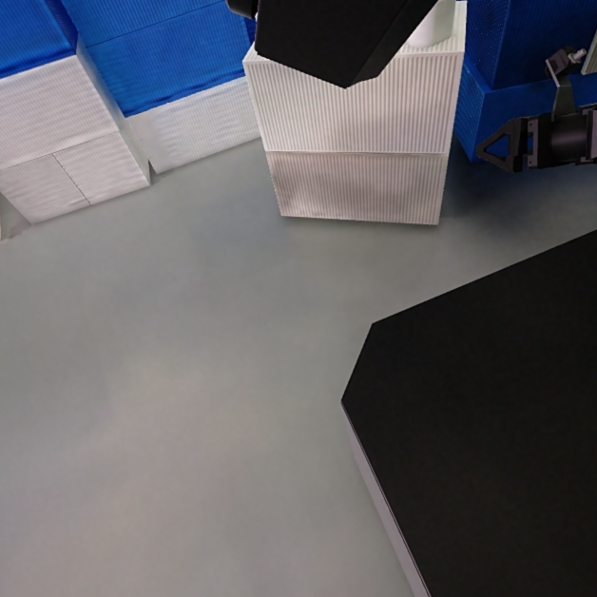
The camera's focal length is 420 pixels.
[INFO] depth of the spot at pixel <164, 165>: 102.1 centimeters
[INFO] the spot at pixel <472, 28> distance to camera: 77.1 centimeters
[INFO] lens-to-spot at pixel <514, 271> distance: 42.9 centimeters
